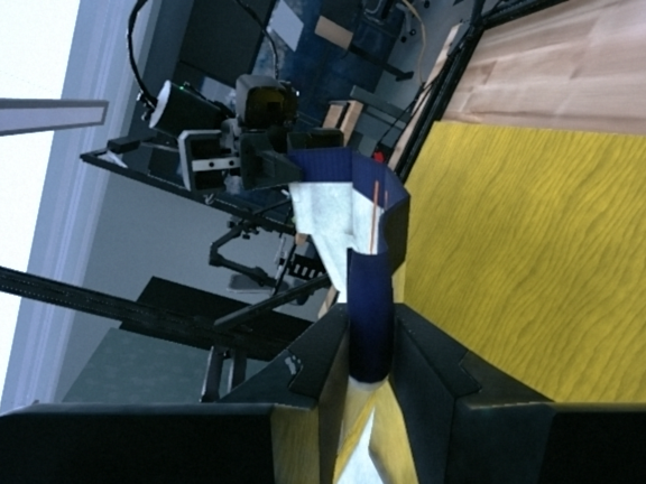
<question>whether pixel (x=341, y=327) is farther from the viewer than pixel (x=411, y=305)
(Y/N)</question>
<answer>N</answer>
<question>whether pixel (x=637, y=91) is farther from the viewer than pixel (x=407, y=151)
(Y/N)</question>
<answer>N</answer>
<question>whether pixel (x=505, y=7) is farther from the viewer than pixel (x=569, y=384)
(Y/N)</question>
<answer>Y</answer>
<question>Now find how far pixel (x=407, y=151) is from pixel (x=505, y=7). Give it in centimeters.</question>
<answer>Measured in 3D, the distance from pixel (x=505, y=7) to pixel (x=407, y=151) is 28.3cm.</answer>
<question>Please tell me the depth of pixel (x=621, y=323) as seen from the camera. Give it in centimeters.</question>
<answer>In this image, the depth of pixel (x=621, y=323) is roughly 13.7cm.</answer>
<question>Pixel (x=569, y=384) is how far from pixel (x=411, y=305)? Give it in centimeters.</question>
<answer>The direct distance between pixel (x=411, y=305) and pixel (x=569, y=384) works out to 16.3cm.</answer>
